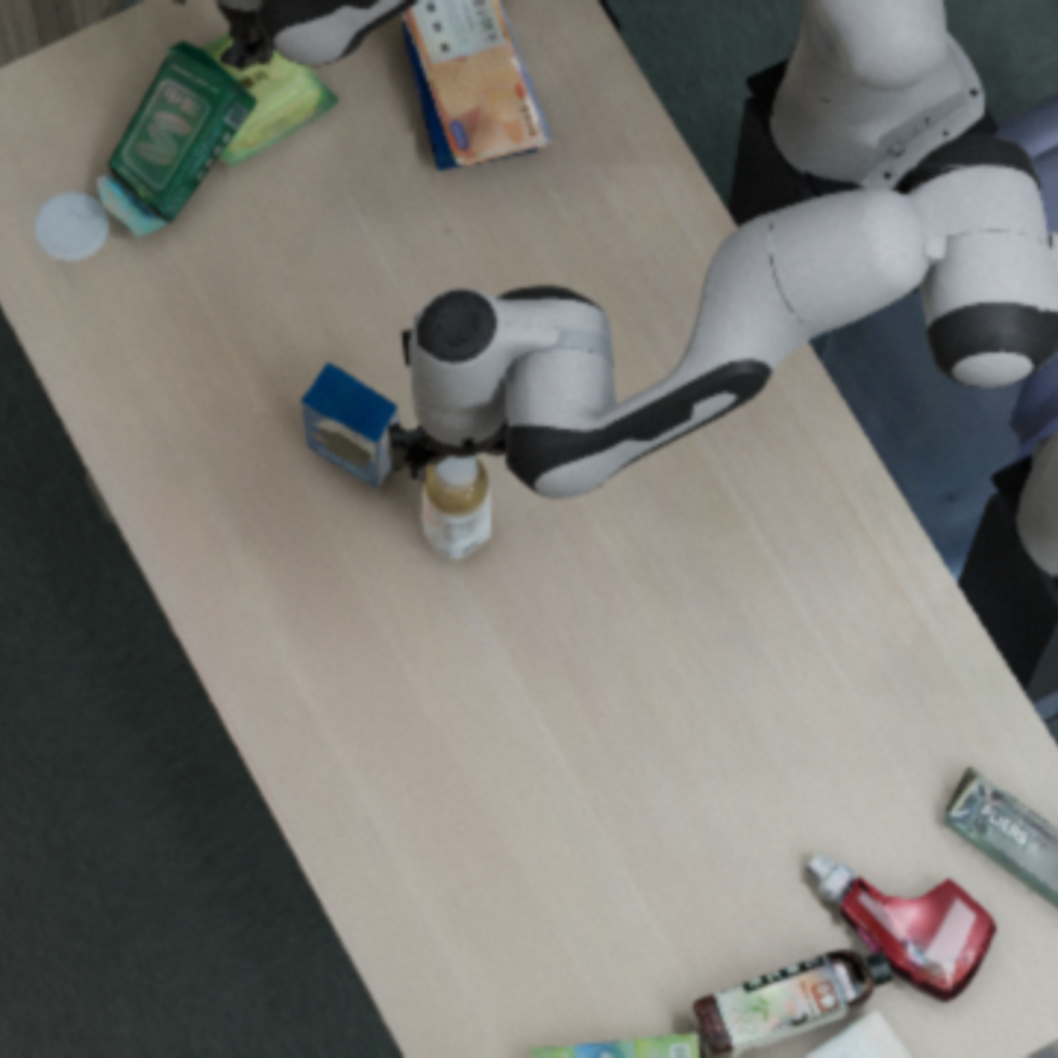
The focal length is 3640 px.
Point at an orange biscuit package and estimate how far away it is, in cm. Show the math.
Location: (468, 66)
Endpoints: (432, 91), (522, 58)
Apparent size = sqrt((522 - 432)**2 + (91 - 58)**2) = 96 px
True size ~ 10.0 cm
Distance from the camera = focal length * true size / apparent size = 3640 * 10.0 / 96 = 379.2 cm
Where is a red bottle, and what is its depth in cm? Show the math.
Location: (941, 918)
Endpoints: (887, 957), (960, 885)
Apparent size = sqrt((960 - 887)**2 + (957 - 885)**2) = 103 px
True size ~ 9.9 cm
Distance from the camera = focal length * true size / apparent size = 3640 * 9.9 / 103 = 349.9 cm
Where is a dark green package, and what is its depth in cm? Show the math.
Location: (174, 104)
Endpoints: (115, 215), (220, 67)
Apparent size = sqrt((220 - 115)**2 + (215 - 67)**2) = 181 px
True size ~ 18.7 cm
Distance from the camera = focal length * true size / apparent size = 3640 * 18.7 / 181 = 376.1 cm
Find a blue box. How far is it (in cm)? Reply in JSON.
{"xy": [357, 412], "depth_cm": 352.2}
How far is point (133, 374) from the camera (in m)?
3.683
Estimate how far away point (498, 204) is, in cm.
375.1
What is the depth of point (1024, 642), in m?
3.763
